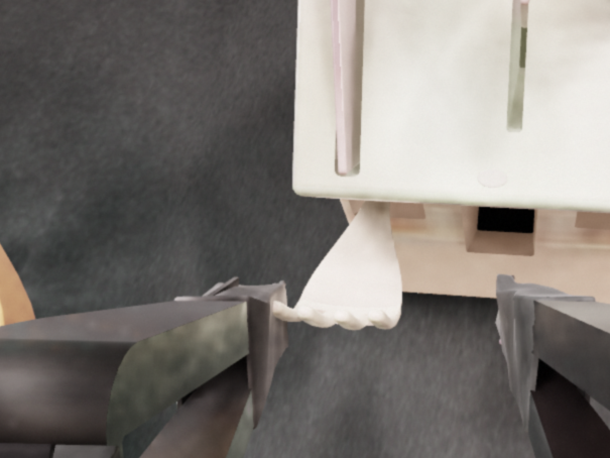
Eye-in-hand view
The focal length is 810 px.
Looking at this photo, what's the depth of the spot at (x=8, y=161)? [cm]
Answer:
29.1 cm.
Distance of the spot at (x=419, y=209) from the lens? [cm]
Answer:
20.3 cm.
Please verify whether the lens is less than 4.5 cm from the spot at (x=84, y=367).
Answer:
No.
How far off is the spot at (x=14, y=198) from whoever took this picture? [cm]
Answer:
28.3 cm.
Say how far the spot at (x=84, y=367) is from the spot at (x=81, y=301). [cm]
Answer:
18.6 cm.
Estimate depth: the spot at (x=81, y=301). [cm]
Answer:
26.1 cm.
